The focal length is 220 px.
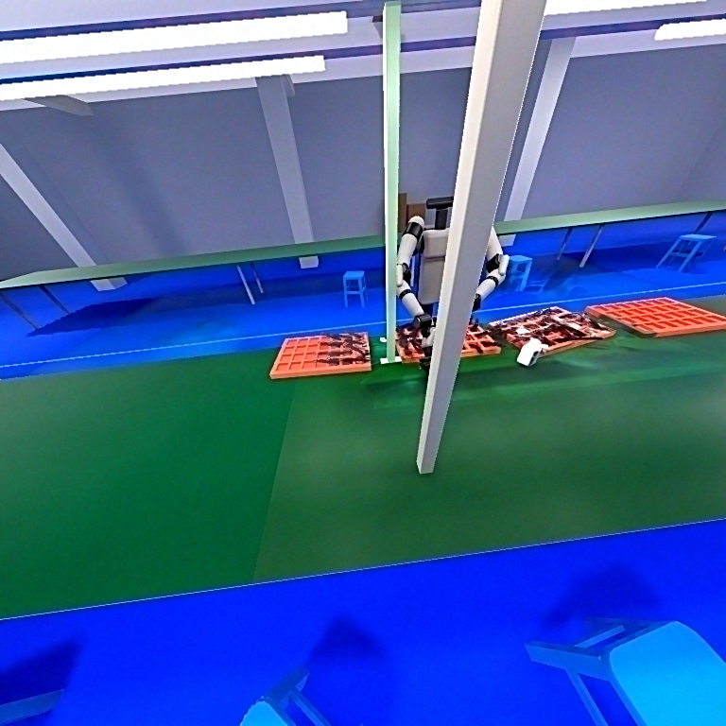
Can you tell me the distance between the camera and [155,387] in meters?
1.135

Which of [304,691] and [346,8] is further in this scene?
[304,691]

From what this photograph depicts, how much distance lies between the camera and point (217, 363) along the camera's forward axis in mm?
1255

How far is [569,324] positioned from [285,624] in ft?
6.639

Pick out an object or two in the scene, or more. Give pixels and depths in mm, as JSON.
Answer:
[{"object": "pale green post", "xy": [391, 71], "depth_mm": 549}, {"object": "orange tray", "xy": [555, 333], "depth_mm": 1198}]

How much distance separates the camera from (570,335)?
1.136 meters

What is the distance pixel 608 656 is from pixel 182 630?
1528 mm

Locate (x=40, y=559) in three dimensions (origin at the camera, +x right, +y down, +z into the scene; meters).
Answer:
(-0.876, 0.532, 0.599)

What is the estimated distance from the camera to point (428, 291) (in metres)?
1.361

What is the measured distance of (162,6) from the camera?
463 mm

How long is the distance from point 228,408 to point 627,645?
1448 mm

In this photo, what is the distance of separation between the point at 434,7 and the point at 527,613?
1.998 m

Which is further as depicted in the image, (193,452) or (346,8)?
(193,452)

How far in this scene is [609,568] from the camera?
1.007 metres

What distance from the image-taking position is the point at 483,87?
0.211 m

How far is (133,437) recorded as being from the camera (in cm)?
89.6

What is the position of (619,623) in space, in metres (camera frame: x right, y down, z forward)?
(0.861, 0.874, 0.741)

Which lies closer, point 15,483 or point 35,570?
point 35,570
